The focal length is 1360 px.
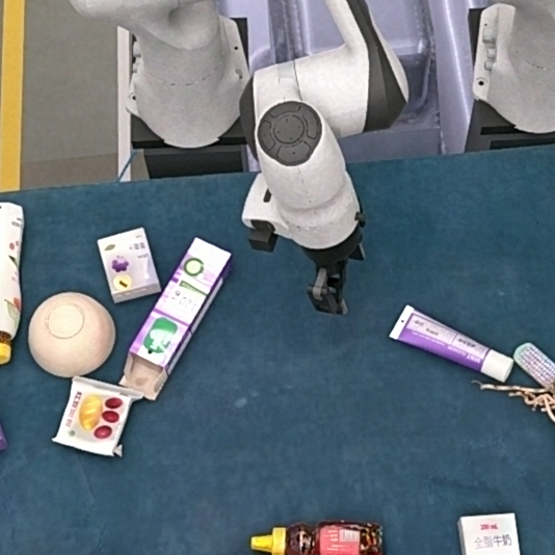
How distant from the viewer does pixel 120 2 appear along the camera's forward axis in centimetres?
162.9

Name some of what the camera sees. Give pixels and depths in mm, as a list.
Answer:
- toothpaste box (162, 327): 1807 mm
- toothpaste tube (414, 324): 1826 mm
- bowl (55, 338): 1789 mm

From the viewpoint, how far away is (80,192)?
1.937 meters

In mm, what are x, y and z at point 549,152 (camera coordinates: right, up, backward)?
(389, 179, -1942)

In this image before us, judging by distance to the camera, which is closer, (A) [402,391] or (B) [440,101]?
(A) [402,391]

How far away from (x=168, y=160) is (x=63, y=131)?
881 millimetres

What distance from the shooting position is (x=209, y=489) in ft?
5.766

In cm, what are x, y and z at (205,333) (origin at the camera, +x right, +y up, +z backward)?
(-9.8, -7.5, -184.5)

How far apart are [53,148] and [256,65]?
563 mm

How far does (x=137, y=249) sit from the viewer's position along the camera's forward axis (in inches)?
73.25

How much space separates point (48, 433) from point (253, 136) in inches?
21.73

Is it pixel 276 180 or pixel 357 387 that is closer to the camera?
pixel 276 180

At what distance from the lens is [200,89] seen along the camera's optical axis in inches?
72.50

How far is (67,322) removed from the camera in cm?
179.7

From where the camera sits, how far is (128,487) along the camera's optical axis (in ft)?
5.779

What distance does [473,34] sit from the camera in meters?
2.000

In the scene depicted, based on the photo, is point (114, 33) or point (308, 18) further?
point (114, 33)

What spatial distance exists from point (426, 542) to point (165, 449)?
0.358 meters
